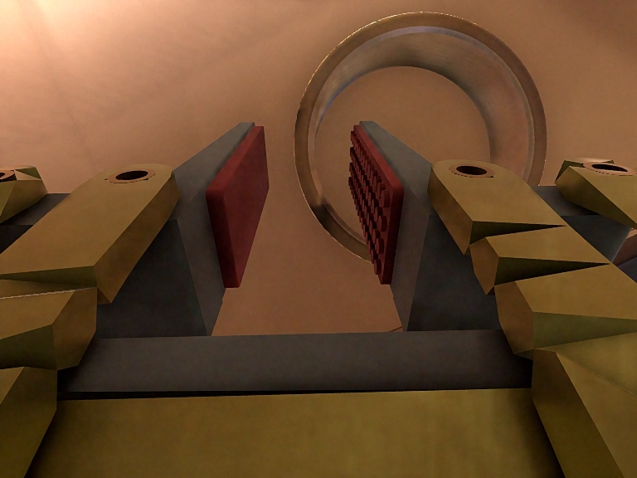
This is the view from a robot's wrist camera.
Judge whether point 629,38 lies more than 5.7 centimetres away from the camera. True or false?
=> True
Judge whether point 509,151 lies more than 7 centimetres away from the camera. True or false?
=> True
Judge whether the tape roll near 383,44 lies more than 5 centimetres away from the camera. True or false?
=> True
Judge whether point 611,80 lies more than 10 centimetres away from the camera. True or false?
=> True
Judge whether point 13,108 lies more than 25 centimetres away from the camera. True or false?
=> False
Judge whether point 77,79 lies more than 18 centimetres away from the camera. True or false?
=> False
